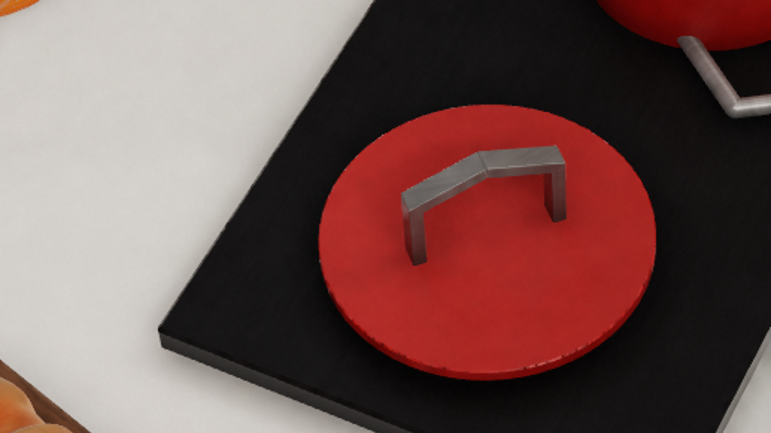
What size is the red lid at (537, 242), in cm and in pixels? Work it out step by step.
Real size ≈ 6.6 cm
Endpoints: (319, 242), (656, 242)
Apparent size = 656 − 319 = 337 px
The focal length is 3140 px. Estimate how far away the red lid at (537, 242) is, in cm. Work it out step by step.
Depth = focal length × real size / apparent size = 3140 × 6.6 / 337 = 61.5 cm
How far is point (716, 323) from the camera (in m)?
0.604
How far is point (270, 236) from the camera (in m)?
0.628
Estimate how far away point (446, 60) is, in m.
0.654
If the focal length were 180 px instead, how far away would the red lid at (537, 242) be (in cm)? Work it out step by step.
Depth = focal length × real size / apparent size = 180 × 6.6 / 337 = 3.5 cm
